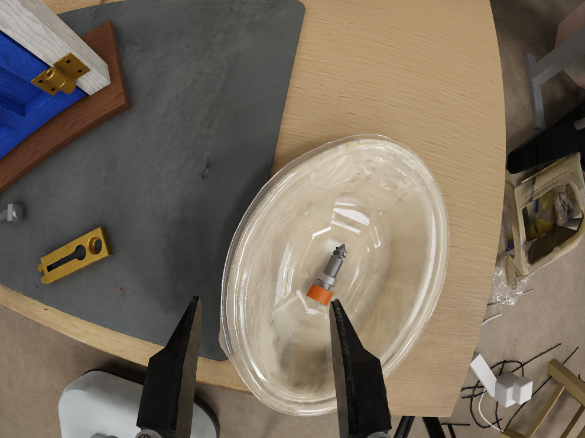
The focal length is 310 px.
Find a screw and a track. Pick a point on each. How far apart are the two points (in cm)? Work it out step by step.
Screw: at (317, 294), depth ≈ 25.1 cm
Track: at (59, 254), depth ≈ 27.5 cm
Offset across the image ≈ 26.7 cm
Depth offset = 27.5 − 25.1 = 2.4 cm
Total distance = √(offset across the image² + depth offset²) = √(26.7² + 2.4²) = 26.8 cm
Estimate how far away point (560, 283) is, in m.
0.954
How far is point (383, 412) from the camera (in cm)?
8.5
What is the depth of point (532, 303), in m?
0.964
